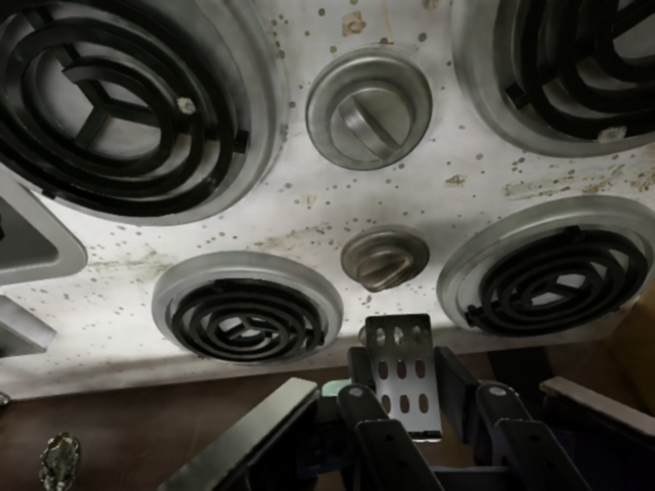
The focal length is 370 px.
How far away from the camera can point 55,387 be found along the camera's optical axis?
36.2cm

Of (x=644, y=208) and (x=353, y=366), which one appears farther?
(x=644, y=208)

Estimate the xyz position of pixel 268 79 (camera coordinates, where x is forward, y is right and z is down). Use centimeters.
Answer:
(13.8, -2.2, -6.2)

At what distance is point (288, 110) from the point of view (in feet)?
0.517

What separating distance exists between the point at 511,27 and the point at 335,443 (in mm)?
151

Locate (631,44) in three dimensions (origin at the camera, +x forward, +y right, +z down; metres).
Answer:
(0.135, 0.111, -0.073)

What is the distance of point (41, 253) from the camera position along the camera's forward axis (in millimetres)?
230

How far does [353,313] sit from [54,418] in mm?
317

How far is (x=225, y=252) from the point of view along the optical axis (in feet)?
0.727

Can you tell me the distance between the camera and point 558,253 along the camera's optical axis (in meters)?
0.209

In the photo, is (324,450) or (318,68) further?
(318,68)

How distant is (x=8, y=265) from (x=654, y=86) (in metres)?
0.341

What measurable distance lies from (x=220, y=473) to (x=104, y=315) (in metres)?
0.240

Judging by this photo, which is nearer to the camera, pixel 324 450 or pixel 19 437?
pixel 324 450

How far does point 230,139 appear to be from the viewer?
0.478 feet

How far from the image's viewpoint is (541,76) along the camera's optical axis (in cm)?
13.4

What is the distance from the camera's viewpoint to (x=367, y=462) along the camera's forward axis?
83 mm
